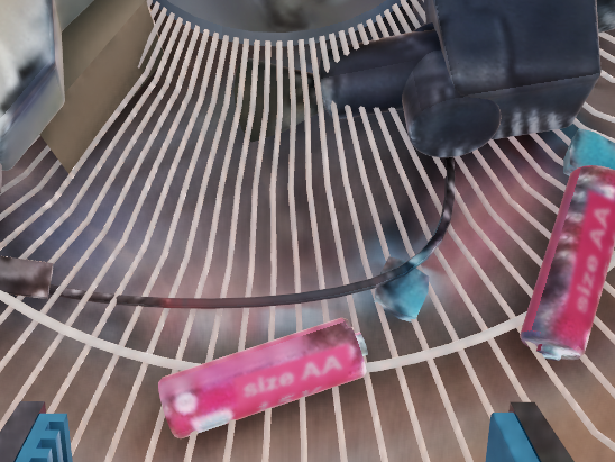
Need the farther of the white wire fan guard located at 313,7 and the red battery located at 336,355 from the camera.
The white wire fan guard is the more distant one.
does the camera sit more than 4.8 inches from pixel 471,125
yes
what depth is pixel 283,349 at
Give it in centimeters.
It's roughly 16.3 centimeters from the lens.
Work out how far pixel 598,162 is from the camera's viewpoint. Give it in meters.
Roughly 0.186 meters.
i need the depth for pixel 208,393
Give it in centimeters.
It's about 15.9 centimeters away.
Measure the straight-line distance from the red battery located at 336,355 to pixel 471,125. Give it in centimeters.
Best guess: 6.4 centimeters.
